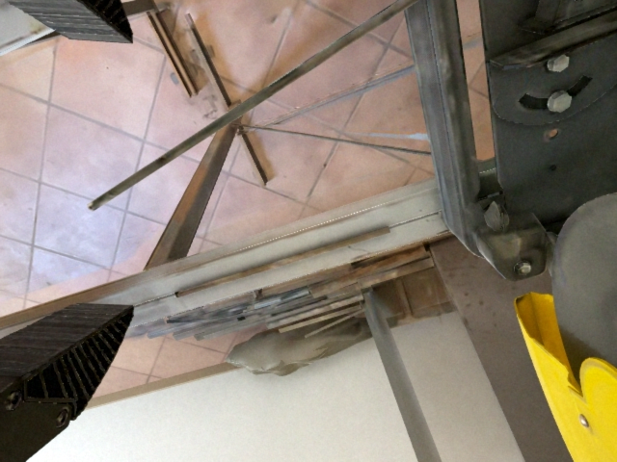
**Distance between the long metal rod at pixel (x=216, y=125) and pixel (x=486, y=161) please
Use inches.**
11.9

**Depth estimate for pixel (x=182, y=8), please. Use inches.**
45.2

**Tell me how far it is between pixel (x=547, y=152) and pixel (x=390, y=140). Use inches.**
41.9

**I'd like to know which is nearer the camera: pixel (x=510, y=194) or the long metal rod at pixel (x=216, y=125).**
long metal rod at pixel (x=216, y=125)

**How far is pixel (x=344, y=102) from me, looking through this camera, in inches?**
51.7

